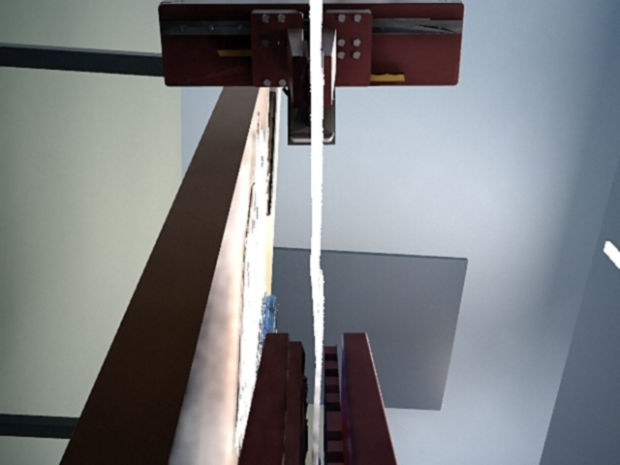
Q1. Find the distance between point (335,359) and the camera.
A1. Roughly 0.113 metres.

Q2. Compare point (207,356) with point (123,360): which one is closer to the camera?
A2. That's point (123,360).

Q3. Tell me how far into the scene point (294,142) sits, measured from the camera.
A3. 0.403 metres or so.

Q4. What's the range from the camera to point (380,21)?
A4. Close to 0.372 metres.

Q5. Is it the case that point (285,13) lies farther from the camera than point (145,459)?
A5. Yep

Q6. how far away is point (123,360) from point (380,21)
A6. roughly 0.222 metres

Q7. Could you tell me how far apart point (145,459) and point (285,13) really are?
A7. Roughly 0.237 metres.

